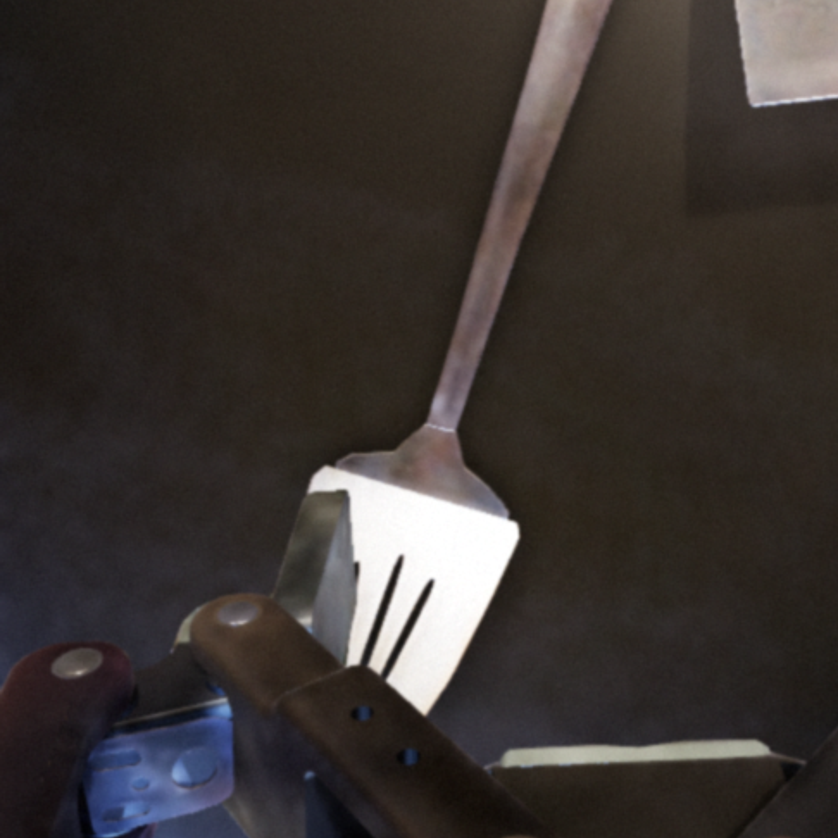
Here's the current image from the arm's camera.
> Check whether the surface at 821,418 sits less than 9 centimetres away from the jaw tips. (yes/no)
no
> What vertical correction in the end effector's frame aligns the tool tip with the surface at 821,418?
5.0 centimetres down
